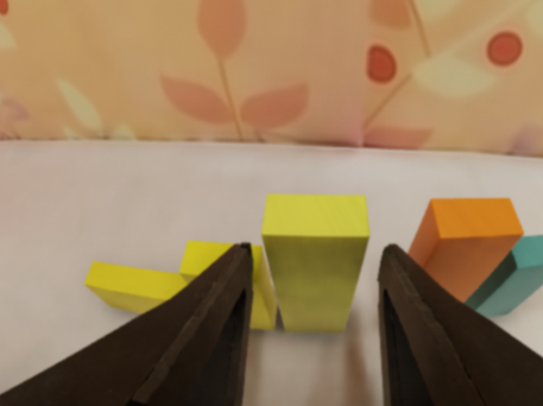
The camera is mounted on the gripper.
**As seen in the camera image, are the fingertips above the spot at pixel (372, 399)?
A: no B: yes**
B: yes

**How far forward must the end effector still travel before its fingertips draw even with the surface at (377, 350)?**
0.5 cm

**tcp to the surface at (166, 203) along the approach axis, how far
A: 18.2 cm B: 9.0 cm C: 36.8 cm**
B: 9.0 cm

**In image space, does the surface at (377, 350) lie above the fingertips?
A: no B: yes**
A: no

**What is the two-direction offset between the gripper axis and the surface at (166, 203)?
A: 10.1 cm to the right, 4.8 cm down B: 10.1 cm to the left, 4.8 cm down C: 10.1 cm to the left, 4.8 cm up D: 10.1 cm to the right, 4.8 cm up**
B: 10.1 cm to the left, 4.8 cm down

